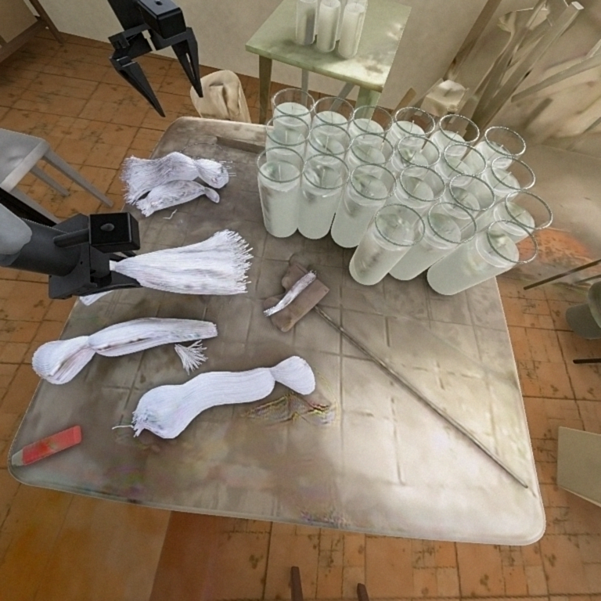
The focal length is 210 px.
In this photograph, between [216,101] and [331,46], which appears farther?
[216,101]

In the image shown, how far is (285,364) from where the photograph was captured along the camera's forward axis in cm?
34.6

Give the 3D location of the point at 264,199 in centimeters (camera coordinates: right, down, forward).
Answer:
(-6.6, -18.3, 37.4)

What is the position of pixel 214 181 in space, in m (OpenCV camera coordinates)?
(-0.191, -0.264, 0.460)

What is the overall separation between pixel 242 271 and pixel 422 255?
0.320m

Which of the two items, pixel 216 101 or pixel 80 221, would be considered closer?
pixel 80 221

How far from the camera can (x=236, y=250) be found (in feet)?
1.269

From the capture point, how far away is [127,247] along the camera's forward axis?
246mm

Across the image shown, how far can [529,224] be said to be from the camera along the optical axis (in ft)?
1.184

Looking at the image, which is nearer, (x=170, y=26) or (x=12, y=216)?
(x=12, y=216)

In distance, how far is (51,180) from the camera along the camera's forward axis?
115.4 cm

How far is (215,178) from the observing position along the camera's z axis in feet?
1.503

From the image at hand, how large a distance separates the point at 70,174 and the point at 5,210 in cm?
129.5

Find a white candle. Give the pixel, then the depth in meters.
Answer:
(355, 214), 0.367 meters

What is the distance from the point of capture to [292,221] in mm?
423

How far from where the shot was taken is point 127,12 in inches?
12.08

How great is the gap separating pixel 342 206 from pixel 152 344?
41.4 cm

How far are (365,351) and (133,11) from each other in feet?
2.127
